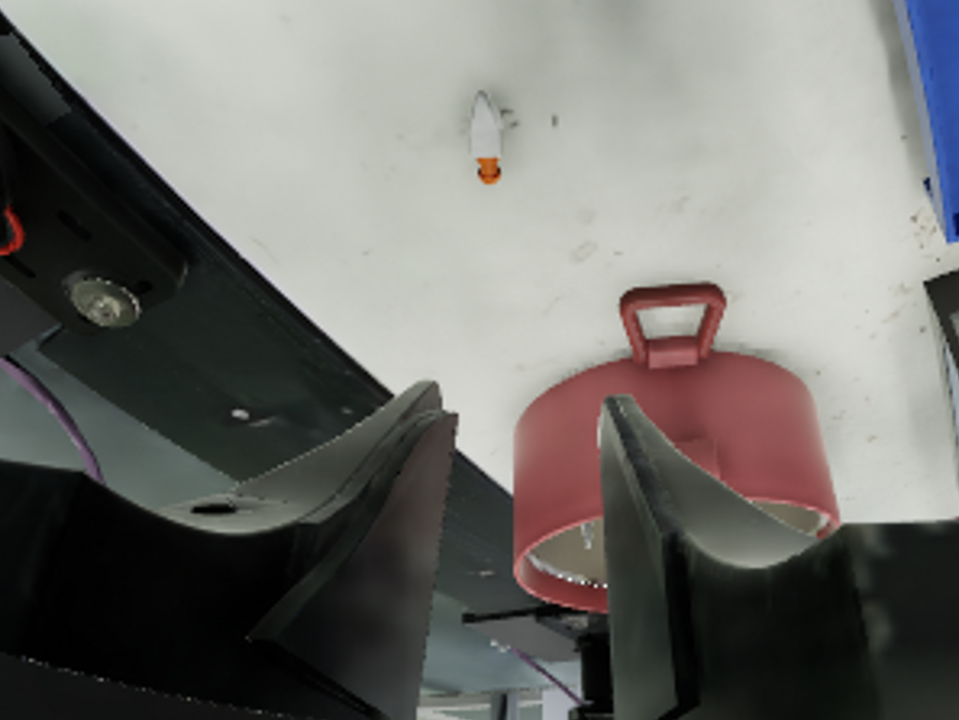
Q1. How far in the gripper's pointing direction does the spot at pixel <166, 195> lie beyond the fingertips (cm)? Just the number.
A1. 8.9

Q2. How far in the gripper's pointing direction does the spot at pixel <4, 305> lie beyond the fingertips (cm)? Just the number.
A2. 7.5

Q3. How far in the gripper's pointing direction does the spot at pixel <699, 440> lie beyond the fingertips (cm)? Just the number.
A3. 5.0

Q4. Need the left-right offset of the spot at pixel <166, 195> wrt the fingertips. Give it in cm. Just the number. Positive means right.
A4. -12.7

Q5. Left/right offset of the spot at pixel <4, 305> with respect to the end effector (cm)? Just the number. Count right as positive.
A5. -22.3

Q6. For the spot at pixel <699, 440>, what's the left/right correction for the gripper (cm)? Just the number. Use signs: + is right.
A6. 5.4

